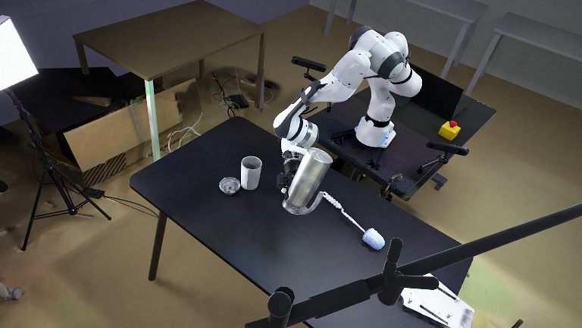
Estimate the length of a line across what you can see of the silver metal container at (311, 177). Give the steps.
Actual span: about 24.5 cm
Edge pixels: (295, 214), (324, 151)
Apparent span = sqrt((324 - 295)^2 + (214 - 151)^2) = 69 px
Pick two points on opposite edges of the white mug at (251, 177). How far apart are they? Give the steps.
Actual span: about 14.0 cm
Edge pixels: (251, 156), (251, 189)
Apparent span = 189 - 156 = 33 px
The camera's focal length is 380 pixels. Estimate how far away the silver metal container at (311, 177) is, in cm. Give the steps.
Distance = focal length * actual span / apparent span = 380 * 24.5 / 69 = 134.9 cm
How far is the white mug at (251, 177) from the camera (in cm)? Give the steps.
Distance = focal length * actual span / apparent span = 380 * 14.0 / 33 = 161.2 cm
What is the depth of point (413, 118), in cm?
216.8
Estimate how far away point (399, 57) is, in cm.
129.3
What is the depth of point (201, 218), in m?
1.475
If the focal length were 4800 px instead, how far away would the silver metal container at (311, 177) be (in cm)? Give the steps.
Distance = focal length * actual span / apparent span = 4800 * 24.5 / 69 = 1704.3 cm
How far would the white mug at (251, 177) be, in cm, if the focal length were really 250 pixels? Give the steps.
Distance = focal length * actual span / apparent span = 250 * 14.0 / 33 = 106.1 cm
